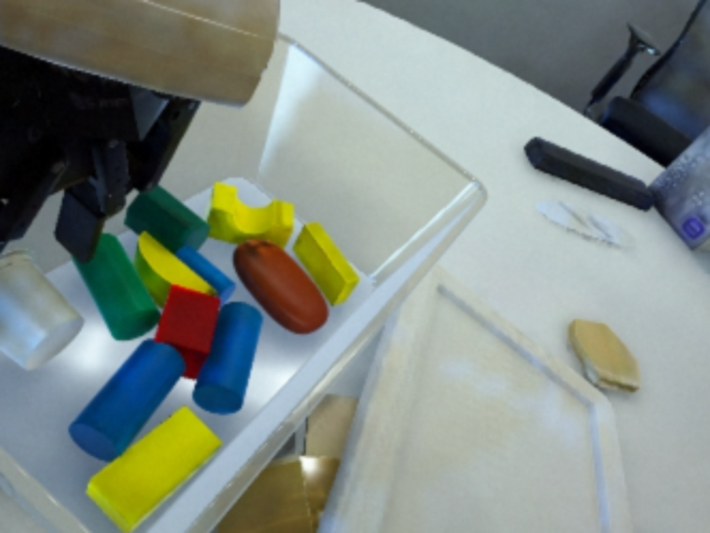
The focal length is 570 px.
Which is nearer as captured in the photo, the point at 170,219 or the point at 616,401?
the point at 170,219

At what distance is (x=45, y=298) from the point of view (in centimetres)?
28.5

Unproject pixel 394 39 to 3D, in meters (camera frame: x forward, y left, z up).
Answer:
(0.834, -0.055, 0.322)

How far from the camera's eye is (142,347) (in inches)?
12.06

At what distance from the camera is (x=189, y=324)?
1.058 ft

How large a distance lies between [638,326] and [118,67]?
609 mm

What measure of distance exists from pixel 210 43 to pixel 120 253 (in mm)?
261

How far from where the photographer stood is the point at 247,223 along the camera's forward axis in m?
0.421

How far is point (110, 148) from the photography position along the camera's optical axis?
0.711 feet

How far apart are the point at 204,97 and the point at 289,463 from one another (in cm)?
19.5

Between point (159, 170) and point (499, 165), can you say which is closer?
point (159, 170)

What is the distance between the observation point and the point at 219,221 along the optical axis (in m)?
0.405

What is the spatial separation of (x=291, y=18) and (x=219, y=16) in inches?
26.96

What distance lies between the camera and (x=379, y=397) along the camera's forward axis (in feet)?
1.006

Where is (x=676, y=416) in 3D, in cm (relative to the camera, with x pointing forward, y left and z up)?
(52.5, -29.2, -13.7)

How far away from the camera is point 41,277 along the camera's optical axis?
29.4 centimetres

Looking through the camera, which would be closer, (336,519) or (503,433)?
(336,519)
